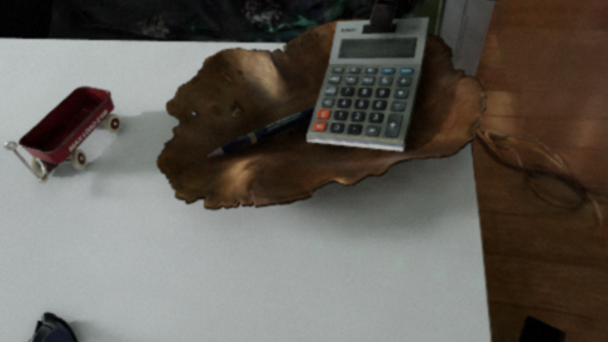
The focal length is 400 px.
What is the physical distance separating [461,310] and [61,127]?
441 millimetres

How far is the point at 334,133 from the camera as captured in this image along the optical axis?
39.0 centimetres

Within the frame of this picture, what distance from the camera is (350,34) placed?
1.393 feet

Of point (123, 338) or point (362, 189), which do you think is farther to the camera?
point (362, 189)

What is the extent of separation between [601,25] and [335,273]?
1978mm

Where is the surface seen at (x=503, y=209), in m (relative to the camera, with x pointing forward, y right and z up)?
(1.181, 0.593, -0.115)

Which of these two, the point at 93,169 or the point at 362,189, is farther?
the point at 93,169

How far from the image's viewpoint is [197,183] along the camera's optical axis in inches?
13.70

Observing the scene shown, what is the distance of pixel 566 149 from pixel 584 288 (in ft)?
1.598

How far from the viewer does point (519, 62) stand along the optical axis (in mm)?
1599

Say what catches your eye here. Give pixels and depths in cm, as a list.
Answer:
- silver calculator [377,90]: 38.9 cm
- red toy cart [48,139]: 43.2 cm
- dark pen [285,124]: 41.0 cm

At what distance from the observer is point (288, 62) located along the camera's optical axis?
447 mm

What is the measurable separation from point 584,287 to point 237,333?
1061mm

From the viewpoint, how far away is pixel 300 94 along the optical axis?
447 millimetres

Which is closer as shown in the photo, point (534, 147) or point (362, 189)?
point (362, 189)

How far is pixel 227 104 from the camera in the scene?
1.416 ft

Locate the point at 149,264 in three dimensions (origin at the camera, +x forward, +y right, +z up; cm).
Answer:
(35.0, -13.6, -8.2)

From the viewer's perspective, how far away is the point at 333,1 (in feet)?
2.690
